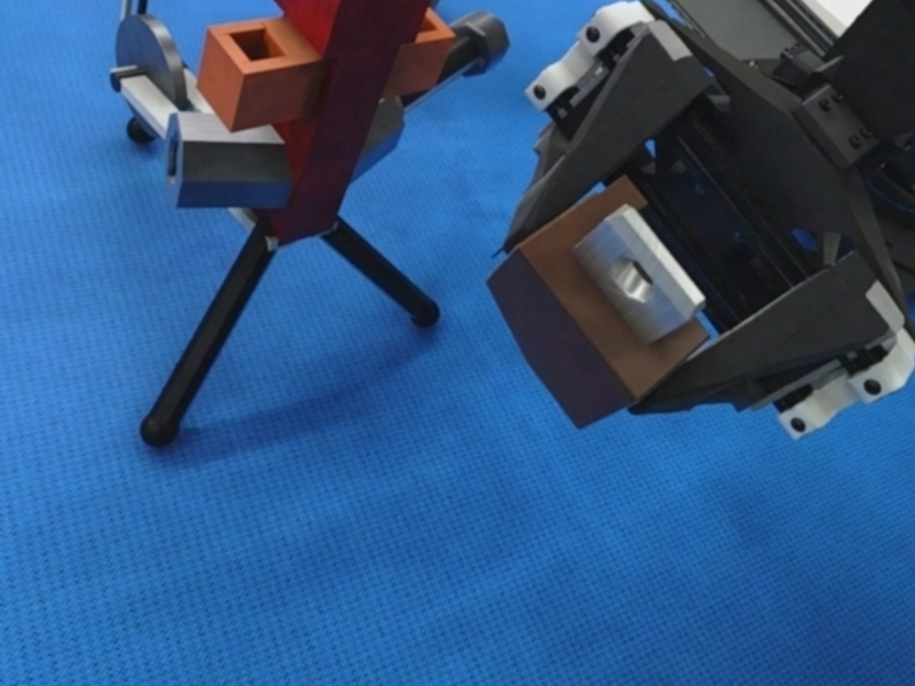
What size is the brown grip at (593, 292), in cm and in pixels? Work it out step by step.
Actual span ≈ 4.8 cm
Opposite edges: (546, 224), (657, 384)
Apparent span = √((657 − 546)² + (384 − 224)²) = 195 px
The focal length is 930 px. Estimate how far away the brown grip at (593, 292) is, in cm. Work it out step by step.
Depth = focal length × actual span ÷ apparent span = 930 × 4.8 ÷ 195 = 22.9 cm
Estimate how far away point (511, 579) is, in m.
0.351
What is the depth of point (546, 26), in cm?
63.8
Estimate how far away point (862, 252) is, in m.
0.300
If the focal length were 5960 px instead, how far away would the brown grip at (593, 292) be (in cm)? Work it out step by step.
Depth = focal length × actual span ÷ apparent span = 5960 × 4.8 ÷ 195 = 146.7 cm
